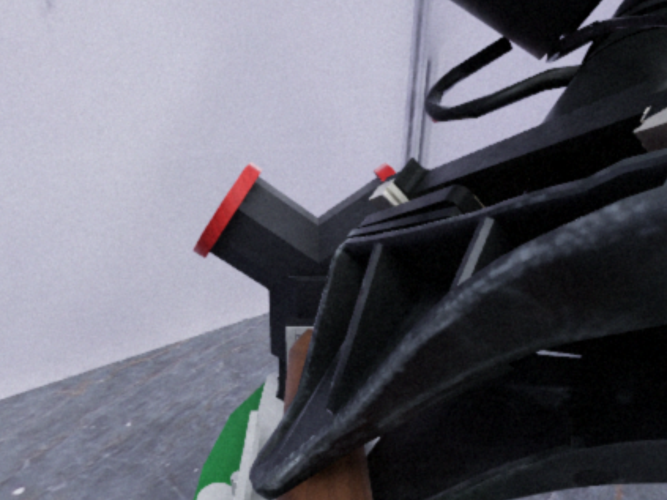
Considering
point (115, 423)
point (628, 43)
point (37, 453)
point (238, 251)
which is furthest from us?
point (115, 423)

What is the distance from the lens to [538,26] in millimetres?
146

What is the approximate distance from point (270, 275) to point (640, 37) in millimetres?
152

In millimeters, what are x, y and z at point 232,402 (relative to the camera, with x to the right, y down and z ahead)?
(-105, 160, 445)

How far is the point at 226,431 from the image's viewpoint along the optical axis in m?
0.23

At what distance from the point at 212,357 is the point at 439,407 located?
0.44 metres

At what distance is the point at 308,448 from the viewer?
110 millimetres

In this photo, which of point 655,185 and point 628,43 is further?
point 628,43

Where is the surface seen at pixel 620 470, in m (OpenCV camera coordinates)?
(0.066, 0.051, 0.102)

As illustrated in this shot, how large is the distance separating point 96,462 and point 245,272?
0.27 meters

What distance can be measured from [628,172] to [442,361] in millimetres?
47

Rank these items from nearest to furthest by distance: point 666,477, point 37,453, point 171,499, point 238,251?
point 666,477, point 238,251, point 171,499, point 37,453

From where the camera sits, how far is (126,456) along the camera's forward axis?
14.44 inches

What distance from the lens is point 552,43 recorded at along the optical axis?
14.8 centimetres

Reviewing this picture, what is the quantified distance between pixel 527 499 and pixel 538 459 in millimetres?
297

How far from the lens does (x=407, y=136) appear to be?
0.82m

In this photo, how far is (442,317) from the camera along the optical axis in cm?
8.7

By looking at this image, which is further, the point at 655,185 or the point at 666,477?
the point at 666,477

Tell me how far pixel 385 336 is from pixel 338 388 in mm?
20

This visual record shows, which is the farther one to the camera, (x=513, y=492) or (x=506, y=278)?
(x=513, y=492)

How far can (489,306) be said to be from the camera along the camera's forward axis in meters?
0.08

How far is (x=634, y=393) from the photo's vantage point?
0.334 ft

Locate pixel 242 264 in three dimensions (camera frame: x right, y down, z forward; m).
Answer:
(-0.044, 0.008, 0.212)
